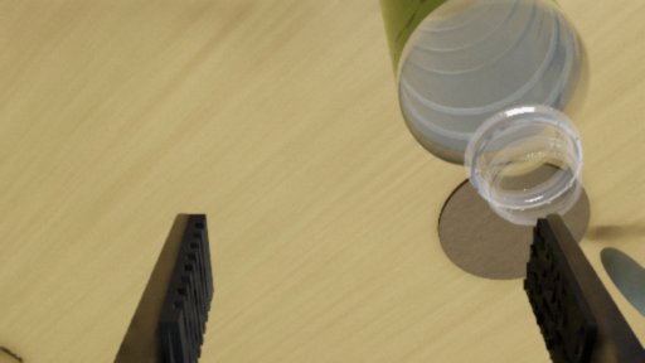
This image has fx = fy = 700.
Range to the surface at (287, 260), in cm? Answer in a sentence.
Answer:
The distance between the lens and the surface at (287, 260) is 49.8 cm.
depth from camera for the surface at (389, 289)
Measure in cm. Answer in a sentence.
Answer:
The camera sees the surface at (389, 289) at a depth of 51.5 cm.
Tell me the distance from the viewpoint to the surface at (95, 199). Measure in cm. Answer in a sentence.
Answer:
The distance between the camera and the surface at (95, 199) comes out to 46.6 cm.
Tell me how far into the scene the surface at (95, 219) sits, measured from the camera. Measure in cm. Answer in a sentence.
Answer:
From the viewpoint of this photo, the surface at (95, 219) is 47.6 cm away.
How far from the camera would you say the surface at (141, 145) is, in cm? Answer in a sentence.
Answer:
The distance from the camera to the surface at (141, 145) is 44.2 cm.
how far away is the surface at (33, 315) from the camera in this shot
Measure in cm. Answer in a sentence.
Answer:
Measured from the camera, the surface at (33, 315) is 53.0 cm away.
